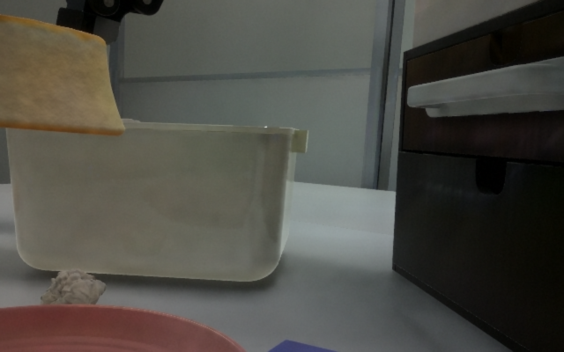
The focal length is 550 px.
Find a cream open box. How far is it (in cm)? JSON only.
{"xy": [153, 218], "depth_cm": 43.9}
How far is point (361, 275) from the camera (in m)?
0.510
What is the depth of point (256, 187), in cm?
43.1
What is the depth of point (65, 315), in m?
0.302
